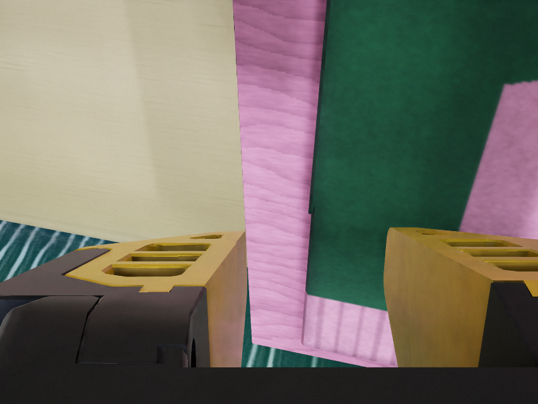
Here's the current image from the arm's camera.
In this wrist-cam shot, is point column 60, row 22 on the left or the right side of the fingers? left
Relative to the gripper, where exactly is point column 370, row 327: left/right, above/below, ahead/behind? right 2.4 centimeters, then down 7.0 centimeters, then forward 7.7 centimeters
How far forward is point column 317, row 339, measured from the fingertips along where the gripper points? about 8.7 centimeters
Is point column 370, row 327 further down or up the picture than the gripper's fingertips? down
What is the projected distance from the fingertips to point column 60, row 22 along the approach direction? about 15.9 centimeters
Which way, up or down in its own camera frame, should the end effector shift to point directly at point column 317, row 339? down
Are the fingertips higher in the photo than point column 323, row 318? yes
